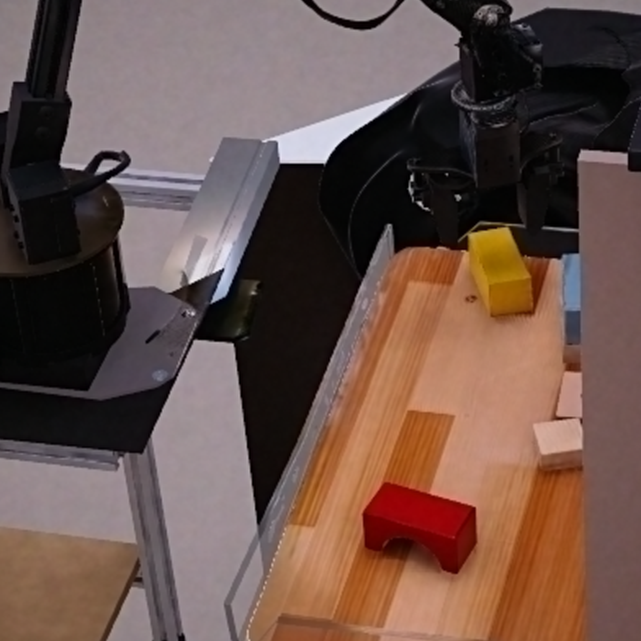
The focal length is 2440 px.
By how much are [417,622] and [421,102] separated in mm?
525

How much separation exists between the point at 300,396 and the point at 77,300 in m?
0.52

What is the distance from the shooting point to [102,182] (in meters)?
1.52

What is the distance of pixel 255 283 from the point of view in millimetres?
1661

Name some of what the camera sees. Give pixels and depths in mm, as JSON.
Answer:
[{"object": "yellow block", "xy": [489, 259], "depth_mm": 1616}, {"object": "plain wooden block", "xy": [560, 435], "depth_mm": 1490}, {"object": "red arch", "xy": [386, 507], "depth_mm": 1428}]

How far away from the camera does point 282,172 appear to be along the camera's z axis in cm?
185.1

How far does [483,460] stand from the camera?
150.0cm

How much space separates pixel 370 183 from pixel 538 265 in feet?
0.62

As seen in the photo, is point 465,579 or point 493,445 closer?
point 465,579

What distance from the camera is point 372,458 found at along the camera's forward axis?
4.954 ft

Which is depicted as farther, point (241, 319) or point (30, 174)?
point (241, 319)

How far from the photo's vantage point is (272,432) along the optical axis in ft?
6.61

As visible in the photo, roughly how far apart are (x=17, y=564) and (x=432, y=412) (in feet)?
1.90

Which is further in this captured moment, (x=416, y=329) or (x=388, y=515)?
(x=416, y=329)

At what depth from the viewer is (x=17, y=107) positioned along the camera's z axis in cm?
144.2

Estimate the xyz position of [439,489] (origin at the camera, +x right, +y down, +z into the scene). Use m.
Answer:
(0.072, 0.103, 1.482)

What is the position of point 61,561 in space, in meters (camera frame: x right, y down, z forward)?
(-0.213, 0.198, 1.999)

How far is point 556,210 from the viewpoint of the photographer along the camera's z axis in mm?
1792
